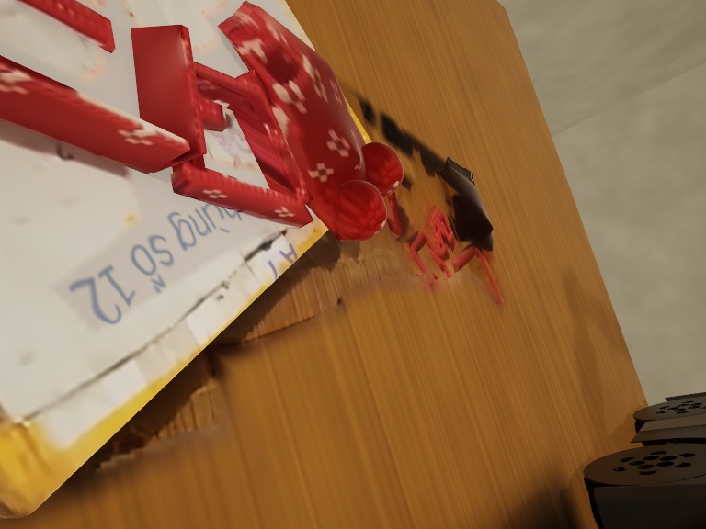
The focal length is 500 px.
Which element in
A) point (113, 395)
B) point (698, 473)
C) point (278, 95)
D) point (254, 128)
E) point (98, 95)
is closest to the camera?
point (113, 395)

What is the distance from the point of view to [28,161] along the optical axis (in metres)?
0.244

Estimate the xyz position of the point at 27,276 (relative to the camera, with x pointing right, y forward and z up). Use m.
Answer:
(-0.149, 0.227, -0.006)

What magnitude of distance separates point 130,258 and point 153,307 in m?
0.029

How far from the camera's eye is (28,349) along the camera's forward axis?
8.57 inches

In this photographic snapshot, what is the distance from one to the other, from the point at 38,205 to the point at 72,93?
5.7cm

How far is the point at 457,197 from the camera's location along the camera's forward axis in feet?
2.210

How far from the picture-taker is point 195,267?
295 millimetres

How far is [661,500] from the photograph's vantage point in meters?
0.556

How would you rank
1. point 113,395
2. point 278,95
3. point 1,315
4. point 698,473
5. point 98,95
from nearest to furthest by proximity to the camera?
point 1,315 → point 113,395 → point 98,95 → point 278,95 → point 698,473

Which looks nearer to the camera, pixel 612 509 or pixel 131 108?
pixel 131 108

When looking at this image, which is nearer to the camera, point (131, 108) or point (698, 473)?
point (131, 108)

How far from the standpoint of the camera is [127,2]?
1.055ft

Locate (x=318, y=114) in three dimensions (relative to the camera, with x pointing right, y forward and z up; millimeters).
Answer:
(-27, 394, 120)

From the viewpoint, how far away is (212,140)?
1.109 ft

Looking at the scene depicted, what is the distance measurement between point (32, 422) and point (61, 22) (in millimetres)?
215

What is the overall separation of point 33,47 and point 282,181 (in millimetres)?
161

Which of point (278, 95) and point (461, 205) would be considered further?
point (461, 205)

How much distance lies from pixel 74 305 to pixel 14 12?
0.531 ft

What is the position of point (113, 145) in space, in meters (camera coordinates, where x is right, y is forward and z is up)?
(-0.126, 0.261, 0.063)

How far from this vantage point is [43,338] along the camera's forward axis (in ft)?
0.733

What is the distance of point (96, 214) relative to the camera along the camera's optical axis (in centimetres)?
26.1

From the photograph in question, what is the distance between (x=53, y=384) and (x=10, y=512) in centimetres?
5.2
